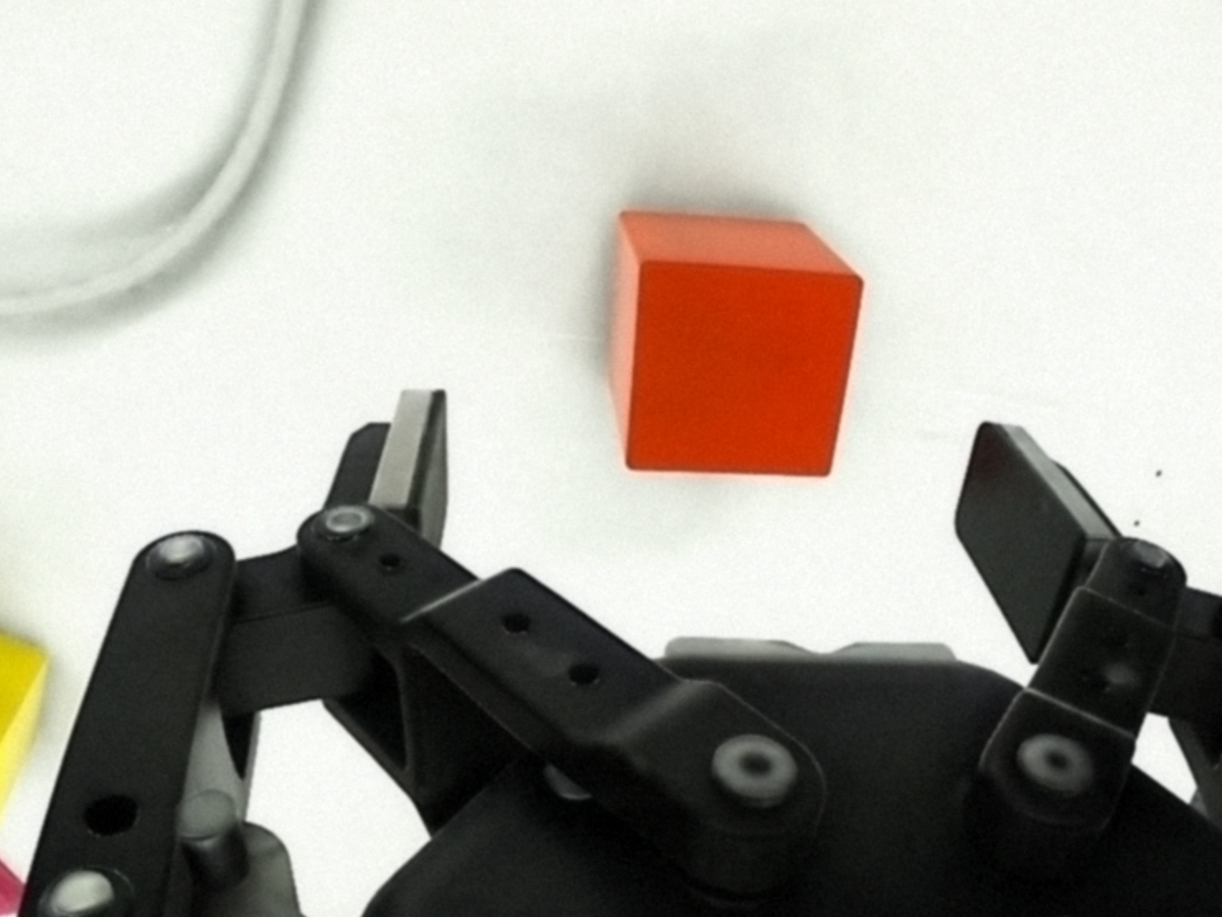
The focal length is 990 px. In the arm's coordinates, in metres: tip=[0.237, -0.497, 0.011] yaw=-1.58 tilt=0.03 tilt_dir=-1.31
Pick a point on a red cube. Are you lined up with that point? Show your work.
Red cube: pixel (749, 342)
Where the gripper would land: (670, 322)
Gap right in the image ≈ 0.017 m
Gap up in the image ≈ -0.003 m
Image right, in the arm's axes = (cos(yaw), sin(yaw)) = (cos(-1.58), sin(-1.58)) = (-0.009, -1.000)
Image up, in the arm's axes = (-sin(yaw), cos(yaw)) = (1.000, -0.009)
Move = gap right × image right + gap up × image up = 0.017 × (-0.009, -1.000) + (-0.003) × (1.000, -0.009) = (-0.003, -0.017) m
Target = tip + move = (0.237, -0.497) + (-0.003, -0.017) = (0.234, -0.514) m
Length of the move = √((-0.003)² + (-0.017)²) = 0.017 m
Lined up (within 0.02 m)? 0.017 < 0.02, so yes
